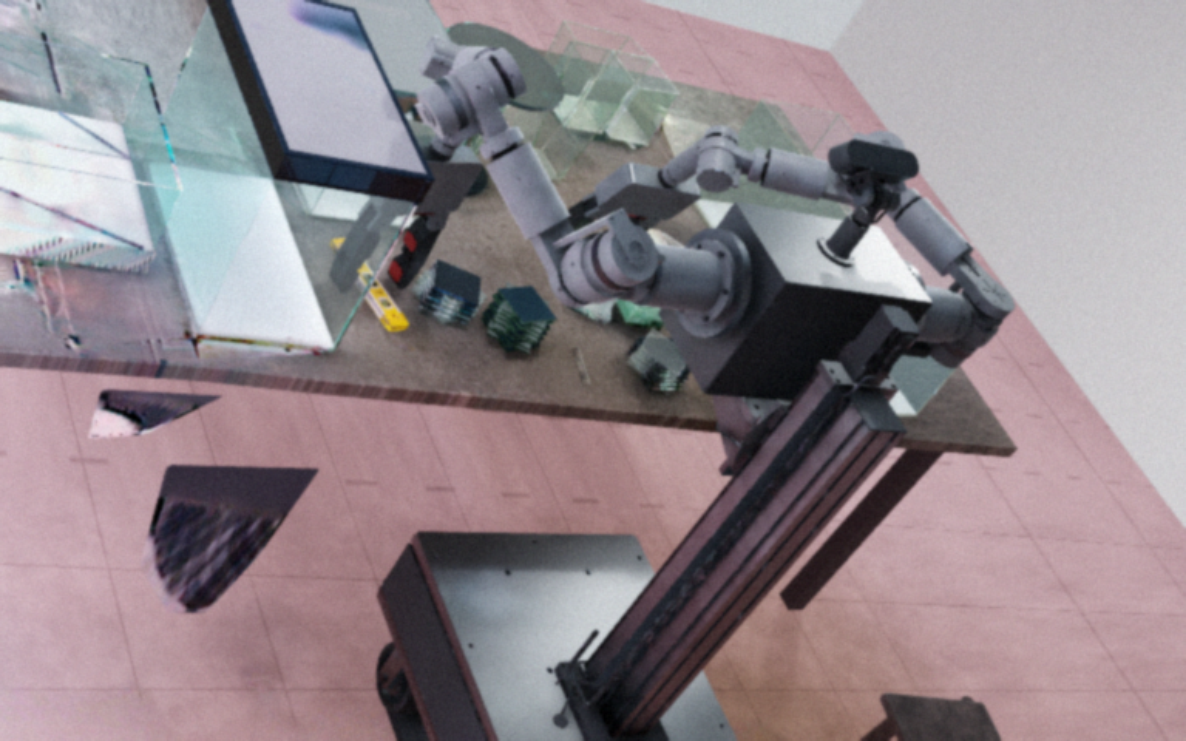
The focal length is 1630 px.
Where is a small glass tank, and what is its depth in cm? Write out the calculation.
Pixel: (660, 93)
Edges: (624, 141), (665, 75)
Size in the image = sqrt((665 - 624)^2 + (141 - 75)^2) = 78 px
True size: about 18.2 cm
Depth = focal length * true size / size in the image = 1630 * 18.2 / 78 = 380.3 cm
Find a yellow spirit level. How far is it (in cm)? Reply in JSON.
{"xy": [376, 297], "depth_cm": 285.3}
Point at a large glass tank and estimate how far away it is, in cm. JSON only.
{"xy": [255, 230], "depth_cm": 245.1}
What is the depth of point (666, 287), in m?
2.37
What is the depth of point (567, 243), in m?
2.34
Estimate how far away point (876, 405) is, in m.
2.46
